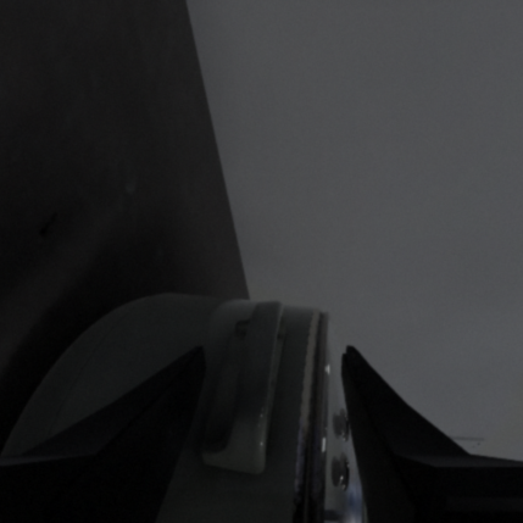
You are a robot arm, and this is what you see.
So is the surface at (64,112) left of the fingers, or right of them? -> left
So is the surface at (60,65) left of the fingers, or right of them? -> left
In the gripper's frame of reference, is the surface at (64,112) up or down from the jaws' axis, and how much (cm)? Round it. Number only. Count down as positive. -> -8
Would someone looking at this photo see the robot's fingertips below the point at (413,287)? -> yes
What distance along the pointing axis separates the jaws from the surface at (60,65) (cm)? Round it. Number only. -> 12
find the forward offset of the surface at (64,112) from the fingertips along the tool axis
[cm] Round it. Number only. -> 11
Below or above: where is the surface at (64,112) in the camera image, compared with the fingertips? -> above
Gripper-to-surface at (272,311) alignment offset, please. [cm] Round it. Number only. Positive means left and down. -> (+0, -1)
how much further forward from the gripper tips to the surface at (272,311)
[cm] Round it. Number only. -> 2
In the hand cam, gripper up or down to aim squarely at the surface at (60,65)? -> up
